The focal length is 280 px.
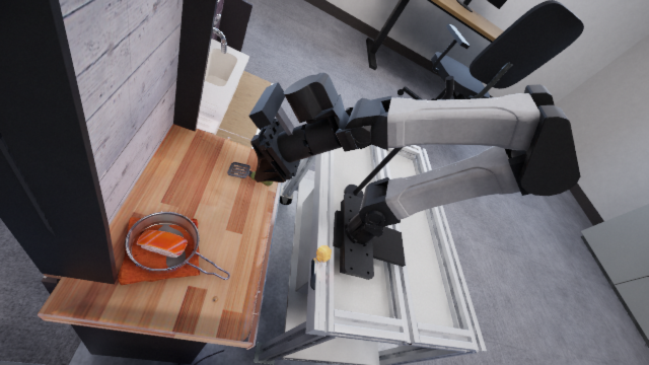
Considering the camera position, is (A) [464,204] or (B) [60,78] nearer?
(B) [60,78]

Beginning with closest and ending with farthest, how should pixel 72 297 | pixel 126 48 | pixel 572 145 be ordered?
pixel 126 48
pixel 572 145
pixel 72 297

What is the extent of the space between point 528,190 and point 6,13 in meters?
0.511

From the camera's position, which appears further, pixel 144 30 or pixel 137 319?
pixel 137 319

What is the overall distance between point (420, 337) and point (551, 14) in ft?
6.397

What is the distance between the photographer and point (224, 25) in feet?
2.966

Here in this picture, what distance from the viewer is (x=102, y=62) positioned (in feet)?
0.894

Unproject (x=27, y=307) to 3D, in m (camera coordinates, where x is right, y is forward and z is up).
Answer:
(-0.794, 0.742, -0.335)

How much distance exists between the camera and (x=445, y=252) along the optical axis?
2.542 feet

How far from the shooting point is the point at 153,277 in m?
0.417

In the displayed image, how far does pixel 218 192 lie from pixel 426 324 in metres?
0.524

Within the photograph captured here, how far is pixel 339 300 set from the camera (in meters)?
0.588

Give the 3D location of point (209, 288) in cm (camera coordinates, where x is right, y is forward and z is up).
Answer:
(-18.7, 45.0, -17.2)

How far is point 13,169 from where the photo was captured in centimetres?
21.3

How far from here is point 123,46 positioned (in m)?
0.298

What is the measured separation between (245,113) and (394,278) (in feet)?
2.173

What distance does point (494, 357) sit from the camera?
1.346 m

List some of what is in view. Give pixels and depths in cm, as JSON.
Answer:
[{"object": "silver metal pan", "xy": [164, 218], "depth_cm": 46.1}, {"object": "orange napkin", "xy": [127, 277], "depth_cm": 40.2}]
